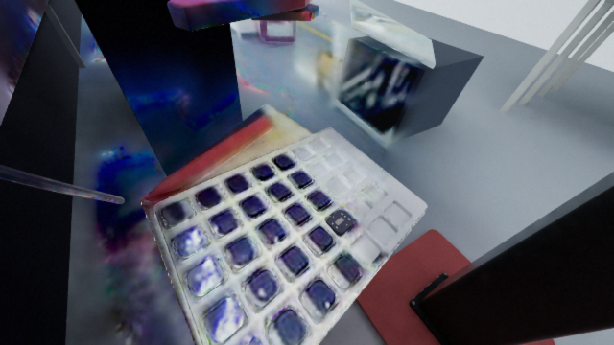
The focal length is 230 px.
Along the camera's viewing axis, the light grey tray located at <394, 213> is 484mm out.
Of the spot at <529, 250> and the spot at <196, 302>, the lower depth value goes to the spot at <196, 302>.
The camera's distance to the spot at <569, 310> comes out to 393mm.
